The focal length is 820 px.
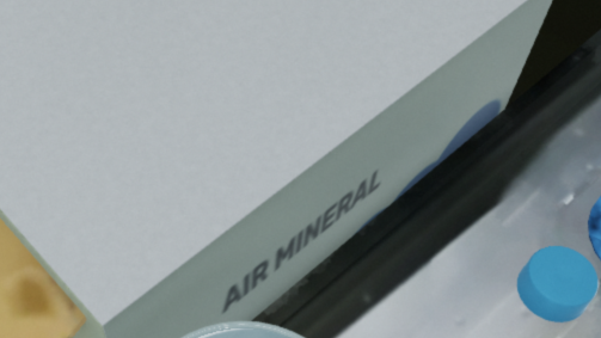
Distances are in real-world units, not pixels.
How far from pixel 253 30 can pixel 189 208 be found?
0.300ft

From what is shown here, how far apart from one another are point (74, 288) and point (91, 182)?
0.043 metres

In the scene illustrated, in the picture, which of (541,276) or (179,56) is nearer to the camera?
(179,56)

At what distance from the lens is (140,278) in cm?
27.0

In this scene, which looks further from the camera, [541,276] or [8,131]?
[541,276]

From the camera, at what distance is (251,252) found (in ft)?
1.029

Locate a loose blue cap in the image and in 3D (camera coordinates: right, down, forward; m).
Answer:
(558,274), at (0.119, 0.049, 0.391)

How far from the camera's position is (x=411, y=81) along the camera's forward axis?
33.0 cm

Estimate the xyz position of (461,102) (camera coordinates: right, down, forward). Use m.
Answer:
(0.074, -0.031, 0.386)

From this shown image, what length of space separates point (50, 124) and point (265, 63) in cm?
8.9

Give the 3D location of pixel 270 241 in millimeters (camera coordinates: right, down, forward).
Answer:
(-12, 29, 321)

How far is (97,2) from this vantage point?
34.4 centimetres

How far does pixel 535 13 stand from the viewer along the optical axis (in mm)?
382

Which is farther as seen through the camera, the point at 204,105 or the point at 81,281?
the point at 204,105

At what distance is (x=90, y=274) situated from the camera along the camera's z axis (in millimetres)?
269

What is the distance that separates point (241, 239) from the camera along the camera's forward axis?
0.298m

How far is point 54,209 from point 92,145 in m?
0.031

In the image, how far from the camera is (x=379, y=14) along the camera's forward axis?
350mm
